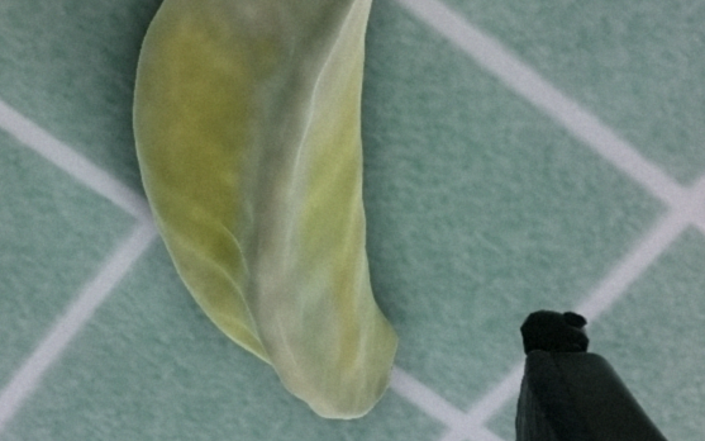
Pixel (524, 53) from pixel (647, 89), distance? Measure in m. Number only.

0.014

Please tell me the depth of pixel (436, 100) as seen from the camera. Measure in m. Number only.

0.169

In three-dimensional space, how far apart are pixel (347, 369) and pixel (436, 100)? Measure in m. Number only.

0.031

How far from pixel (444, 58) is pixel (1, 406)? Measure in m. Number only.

0.069

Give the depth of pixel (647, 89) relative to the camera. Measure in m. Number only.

0.170

